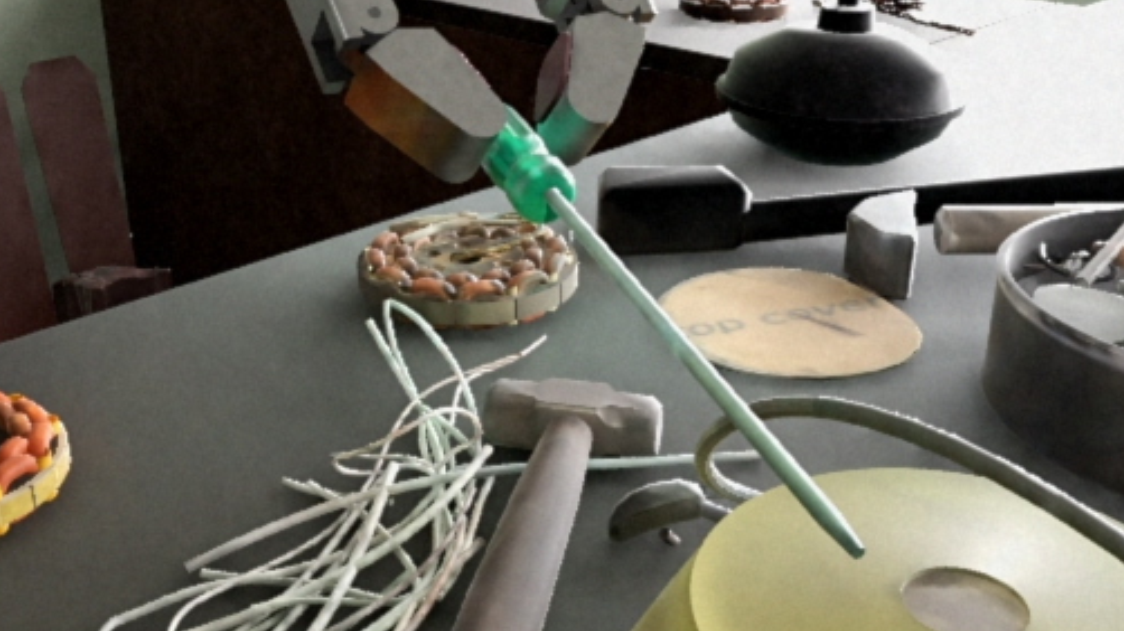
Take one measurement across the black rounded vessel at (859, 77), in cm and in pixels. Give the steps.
Physical span ≈ 14.3 cm
Edges: (797, 22), (931, 141)
Span in the image = √((931 - 797)² + (141 - 22)²) = 179 px
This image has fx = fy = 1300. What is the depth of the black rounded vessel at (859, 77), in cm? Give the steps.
Distance = focal length · physical span / span in the image = 1300 · 14.3 / 179 = 103.9 cm
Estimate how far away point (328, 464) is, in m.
0.609
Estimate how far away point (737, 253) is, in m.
0.848
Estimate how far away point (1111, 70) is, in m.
1.294
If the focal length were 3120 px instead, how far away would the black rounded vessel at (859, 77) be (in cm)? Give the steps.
Distance = focal length · physical span / span in the image = 3120 · 14.3 / 179 = 249.3 cm
